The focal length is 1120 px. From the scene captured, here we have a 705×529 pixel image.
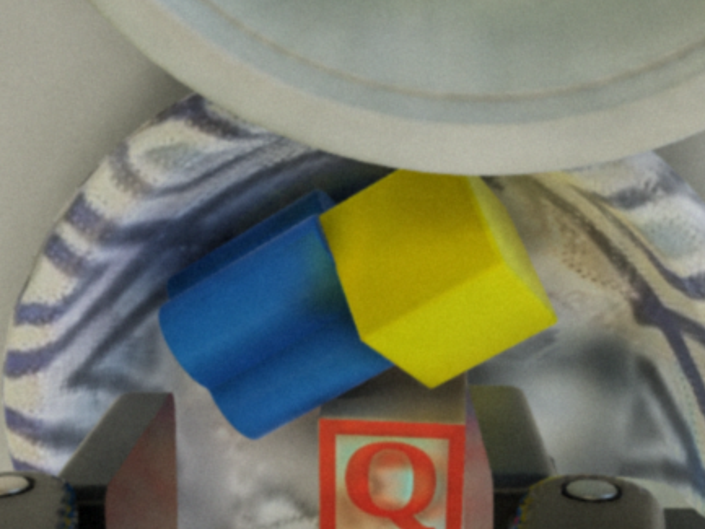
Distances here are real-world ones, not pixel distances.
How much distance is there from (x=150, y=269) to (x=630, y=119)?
0.11m

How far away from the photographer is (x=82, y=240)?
8.13 inches

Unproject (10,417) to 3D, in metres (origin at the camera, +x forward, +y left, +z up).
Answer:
(0.221, 0.067, -0.030)

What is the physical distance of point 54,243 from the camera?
8.19 inches

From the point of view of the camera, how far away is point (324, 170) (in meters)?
0.23

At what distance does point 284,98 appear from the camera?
17.2 cm

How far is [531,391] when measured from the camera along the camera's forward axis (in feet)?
0.82

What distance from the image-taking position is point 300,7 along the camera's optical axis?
0.19 m

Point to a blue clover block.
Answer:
(266, 305)

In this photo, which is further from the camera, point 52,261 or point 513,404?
point 52,261

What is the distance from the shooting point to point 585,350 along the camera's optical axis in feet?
0.81

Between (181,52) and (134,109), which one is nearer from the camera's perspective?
(181,52)

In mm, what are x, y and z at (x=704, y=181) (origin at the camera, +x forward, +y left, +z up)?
(232, -73, 17)

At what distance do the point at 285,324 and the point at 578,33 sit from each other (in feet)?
0.25

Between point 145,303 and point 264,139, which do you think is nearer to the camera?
point 264,139

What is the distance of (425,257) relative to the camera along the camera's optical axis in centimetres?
20.1

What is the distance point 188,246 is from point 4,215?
4.4 cm

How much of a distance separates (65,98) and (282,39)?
75mm

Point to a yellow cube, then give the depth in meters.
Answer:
(429, 261), 0.201 meters
